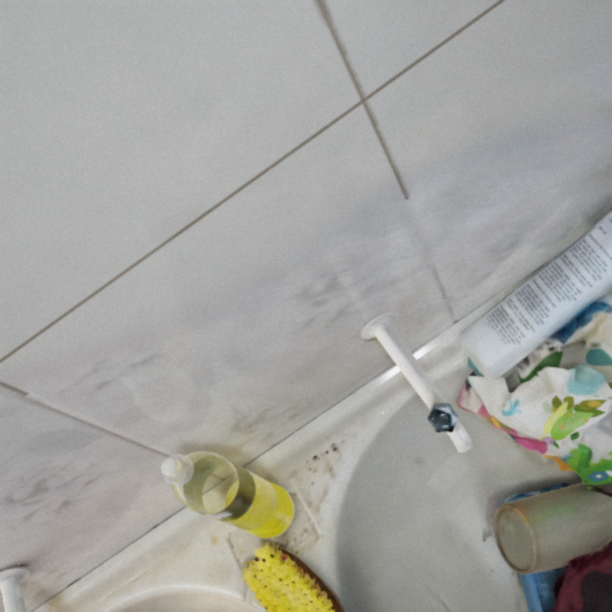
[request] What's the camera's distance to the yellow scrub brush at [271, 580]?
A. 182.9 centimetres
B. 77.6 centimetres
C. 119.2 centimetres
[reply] B.
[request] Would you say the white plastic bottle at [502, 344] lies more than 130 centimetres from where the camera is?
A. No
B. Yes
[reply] A.
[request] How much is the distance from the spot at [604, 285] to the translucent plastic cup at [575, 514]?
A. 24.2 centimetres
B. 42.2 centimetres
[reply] A.
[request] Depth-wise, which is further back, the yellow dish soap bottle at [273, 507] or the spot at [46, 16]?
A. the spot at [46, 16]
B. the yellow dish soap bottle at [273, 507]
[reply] B.
